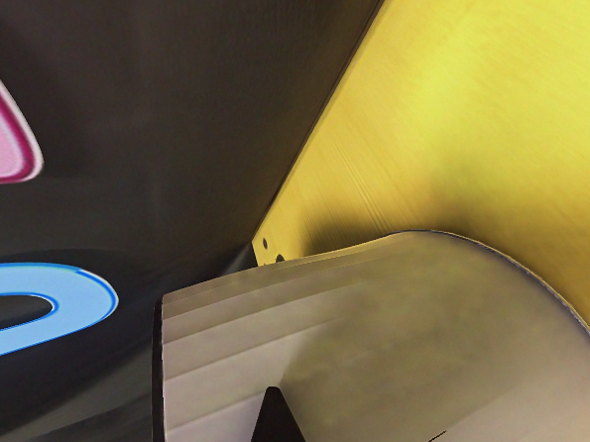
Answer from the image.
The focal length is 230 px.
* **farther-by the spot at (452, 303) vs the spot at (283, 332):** 4.5 cm
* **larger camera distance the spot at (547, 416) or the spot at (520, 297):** the spot at (520, 297)
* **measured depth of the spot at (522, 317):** 16.4 cm
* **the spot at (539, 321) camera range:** 16.6 cm
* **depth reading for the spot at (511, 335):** 15.2 cm
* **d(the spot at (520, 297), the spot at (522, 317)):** 1.6 cm
